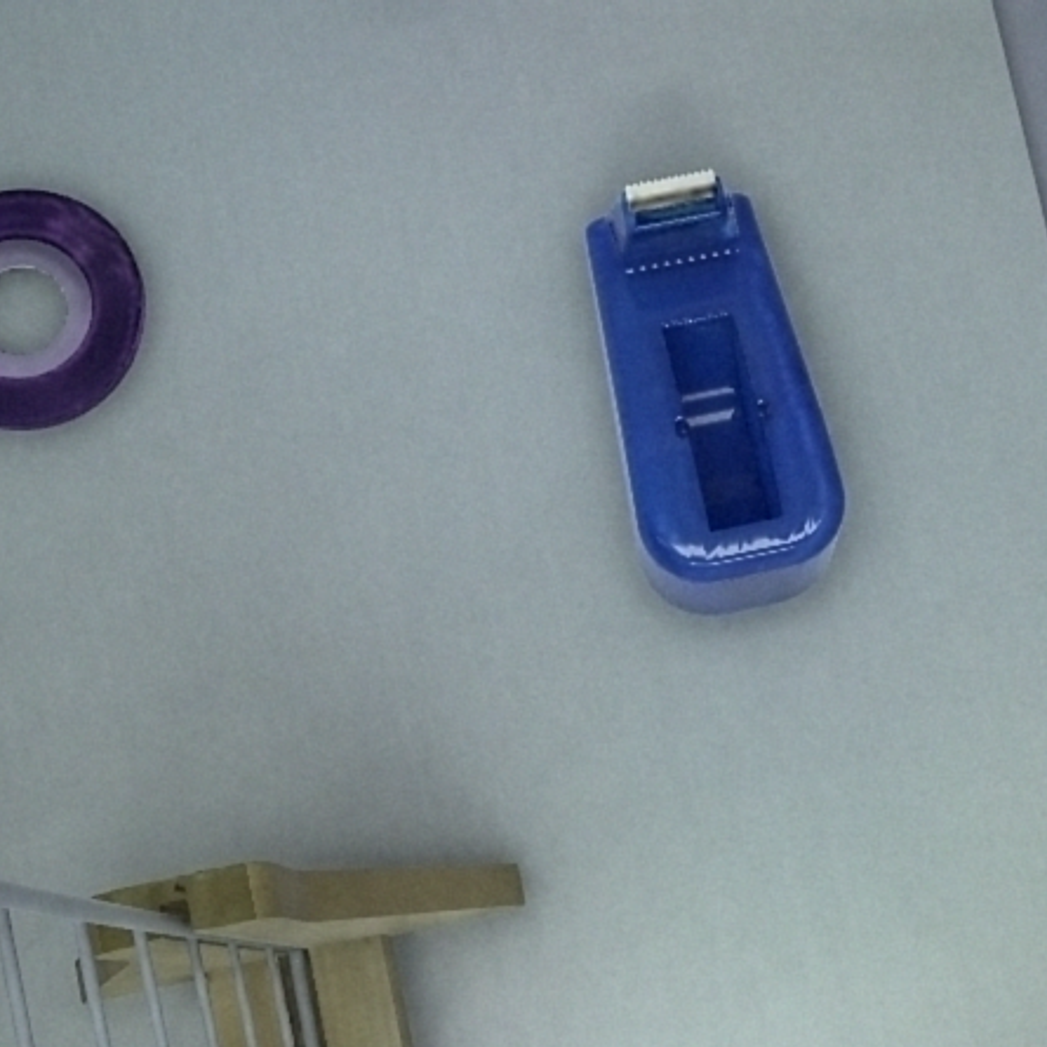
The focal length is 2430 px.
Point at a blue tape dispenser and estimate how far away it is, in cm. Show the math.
Position in the image: (728, 434)
Edge pixels: (682, 176), (755, 609)
Size in pixels = sqrt((755 - 682)**2 + (609 - 176)**2) = 439 px
Real size ~ 12.1 cm
Distance = focal length * real size / size in pixels = 2430 * 12.1 / 439 = 67.0 cm
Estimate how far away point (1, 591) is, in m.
0.686
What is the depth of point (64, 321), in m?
0.698
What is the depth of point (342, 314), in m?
0.704
